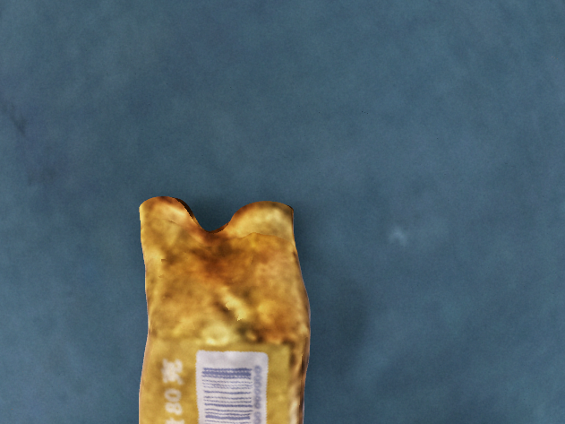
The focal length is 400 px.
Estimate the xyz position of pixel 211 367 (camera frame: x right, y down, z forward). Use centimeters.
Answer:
(-1.9, 4.1, 9.9)

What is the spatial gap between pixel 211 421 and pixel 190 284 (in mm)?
40

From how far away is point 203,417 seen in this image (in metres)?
0.10

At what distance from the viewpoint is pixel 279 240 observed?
128 mm

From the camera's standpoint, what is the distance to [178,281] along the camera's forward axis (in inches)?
4.46

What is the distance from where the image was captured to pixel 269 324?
0.11 meters

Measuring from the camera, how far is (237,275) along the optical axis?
11.7cm

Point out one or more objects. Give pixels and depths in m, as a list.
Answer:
- gold wrapped snack packet [212,321]: 0.104 m

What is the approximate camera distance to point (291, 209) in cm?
12.5

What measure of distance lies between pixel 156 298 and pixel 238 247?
0.104 feet

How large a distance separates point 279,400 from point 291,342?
0.02 meters

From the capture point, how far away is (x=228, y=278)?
0.12 m

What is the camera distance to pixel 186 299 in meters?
0.11

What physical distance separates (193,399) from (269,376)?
0.073 ft

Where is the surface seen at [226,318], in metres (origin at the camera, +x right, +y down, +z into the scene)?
(-0.015, 0.029, 0.105)
